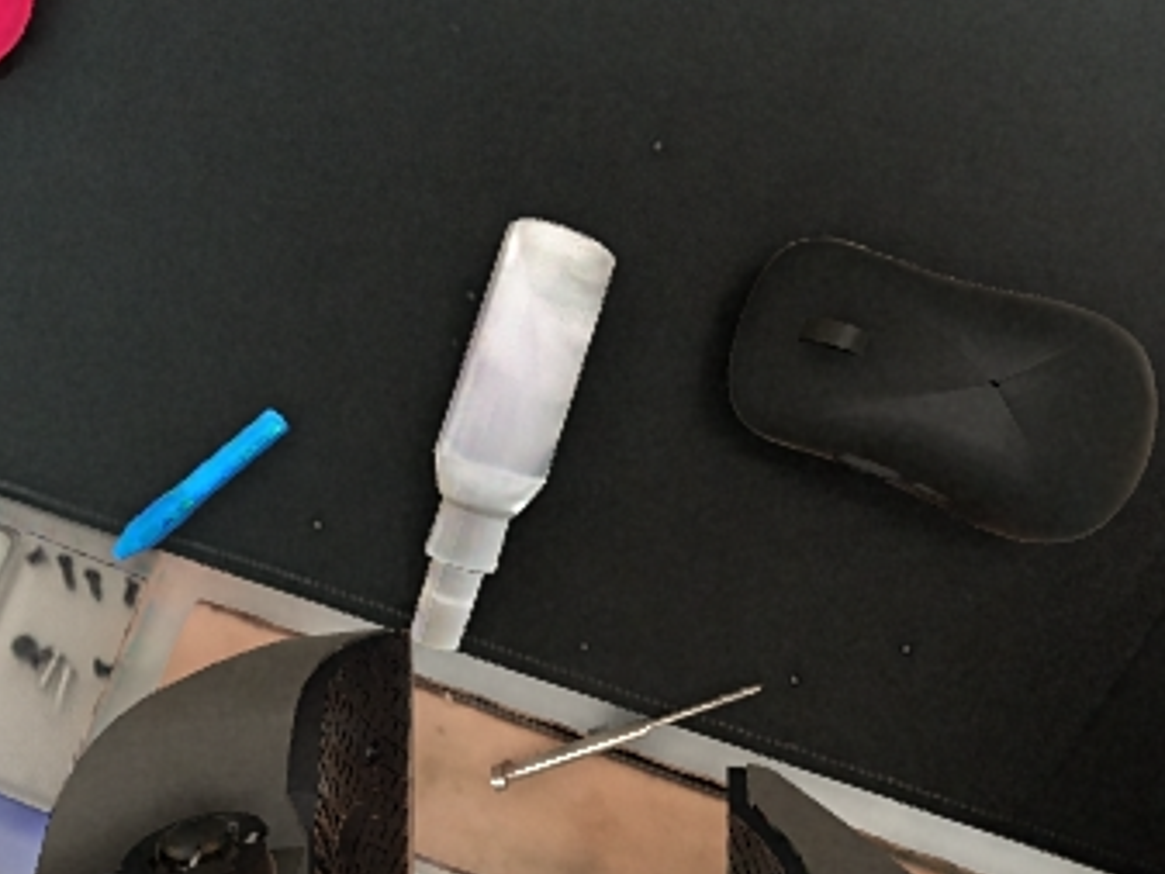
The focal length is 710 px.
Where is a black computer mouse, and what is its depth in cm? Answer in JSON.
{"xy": [834, 361], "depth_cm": 18.1}
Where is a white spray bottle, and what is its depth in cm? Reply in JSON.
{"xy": [475, 471], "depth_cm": 17.6}
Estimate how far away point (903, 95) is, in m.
0.21
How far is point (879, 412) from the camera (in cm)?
17.6
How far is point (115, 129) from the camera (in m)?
0.21
